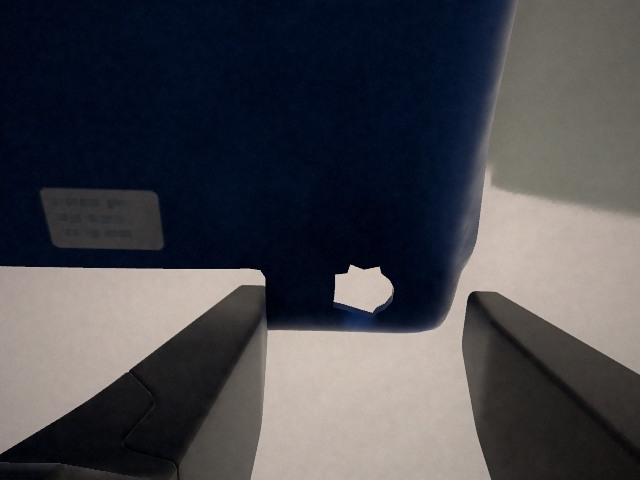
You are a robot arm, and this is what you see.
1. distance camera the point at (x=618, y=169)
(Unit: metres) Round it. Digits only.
0.15
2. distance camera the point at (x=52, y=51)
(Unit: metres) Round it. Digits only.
0.08
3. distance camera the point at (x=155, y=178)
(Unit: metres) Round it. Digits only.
0.09
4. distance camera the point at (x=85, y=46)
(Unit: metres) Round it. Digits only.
0.08
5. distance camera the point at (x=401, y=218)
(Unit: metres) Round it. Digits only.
0.10
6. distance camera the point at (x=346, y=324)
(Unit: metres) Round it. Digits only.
0.11
